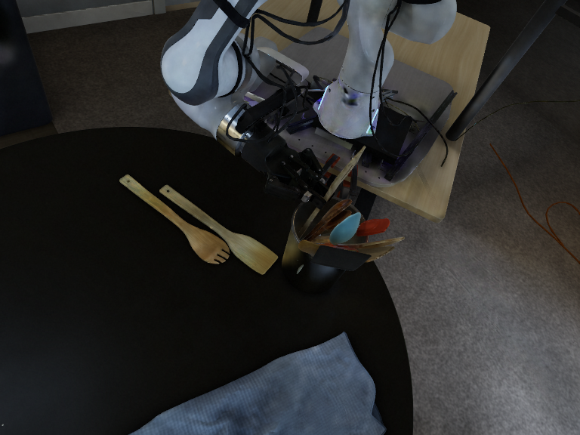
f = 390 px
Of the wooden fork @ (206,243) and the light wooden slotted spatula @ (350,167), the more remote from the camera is the wooden fork.
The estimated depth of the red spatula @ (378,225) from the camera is 66.4 centimeters.
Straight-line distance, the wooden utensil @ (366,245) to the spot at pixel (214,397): 35.2 centimeters.
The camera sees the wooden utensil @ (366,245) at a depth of 58.9 centimeters.
